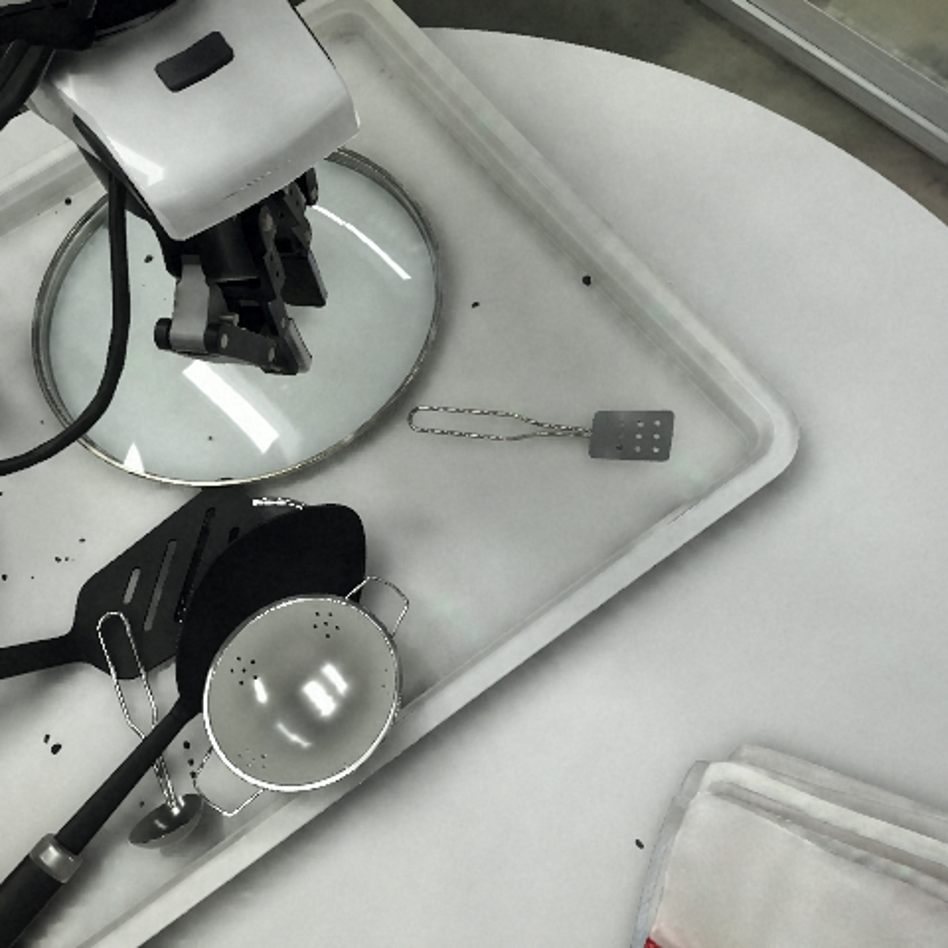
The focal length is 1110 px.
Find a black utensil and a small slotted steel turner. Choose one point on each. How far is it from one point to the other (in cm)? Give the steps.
Black utensil: pixel (214, 607), depth ≈ 56.7 cm
Small slotted steel turner: pixel (601, 449), depth ≈ 60.5 cm
Gap in the image plane ≈ 21.7 cm
Depth gap = 60.5 − 56.7 = 3.8 cm
Distance = √(gap in the image plane² + depth gap²) = √(21.7² + 3.8²) = 22.0 cm
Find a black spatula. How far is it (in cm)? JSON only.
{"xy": [95, 595], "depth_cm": 59.5}
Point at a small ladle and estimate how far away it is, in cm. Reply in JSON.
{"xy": [178, 816], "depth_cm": 54.3}
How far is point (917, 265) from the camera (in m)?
0.65
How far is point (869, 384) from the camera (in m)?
0.62
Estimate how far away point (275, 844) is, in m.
0.52
